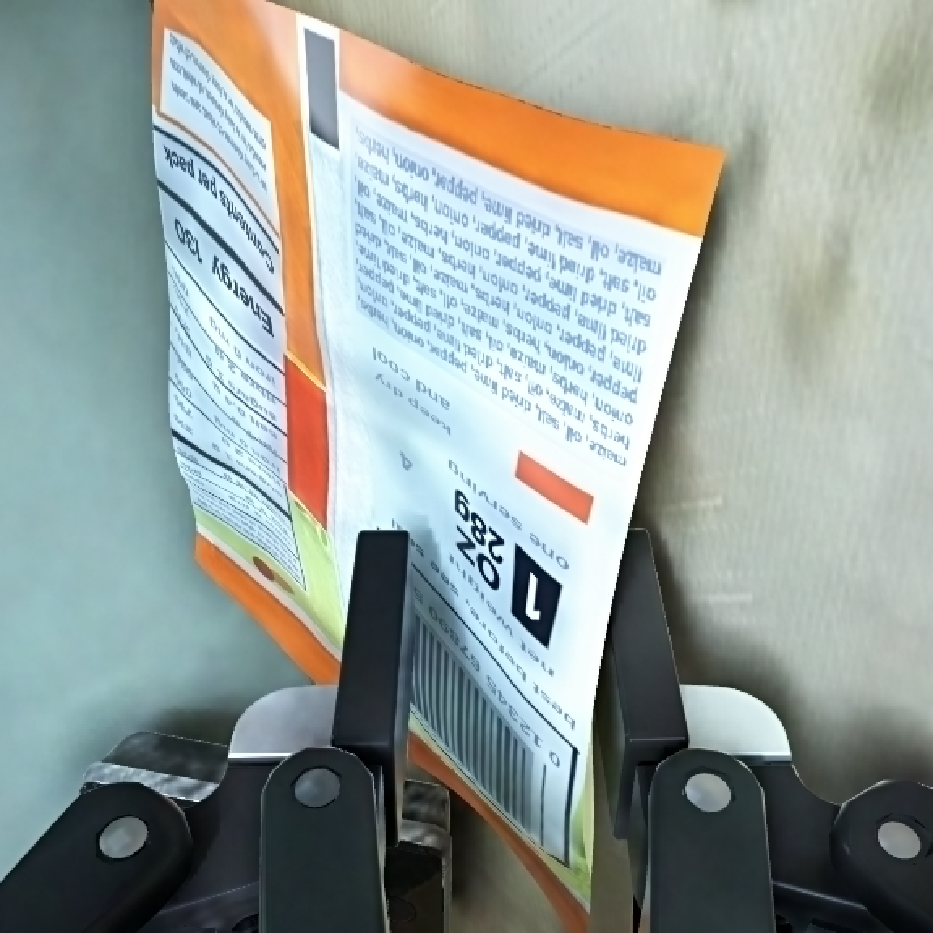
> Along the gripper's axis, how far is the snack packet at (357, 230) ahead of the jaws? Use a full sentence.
The along-axis distance from the fingertips to the snack packet works out to 1 cm.
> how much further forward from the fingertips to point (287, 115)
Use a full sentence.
Looking down the gripper's axis, the fingertips are behind point (287, 115) by 3 cm.
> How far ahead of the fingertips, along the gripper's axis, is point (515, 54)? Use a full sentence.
Only counting the approach direction, point (515, 54) is forward of the fingertip plane by 3 cm.
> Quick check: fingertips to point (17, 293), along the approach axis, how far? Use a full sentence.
The remaining forward travel before the fingers are even with point (17, 293) is 8 cm.
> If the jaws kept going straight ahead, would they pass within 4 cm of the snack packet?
No
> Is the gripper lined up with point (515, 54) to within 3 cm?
No
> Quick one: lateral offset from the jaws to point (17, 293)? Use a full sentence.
Compared with the fingertips, point (17, 293) sits off to the side by 10 cm to the left.
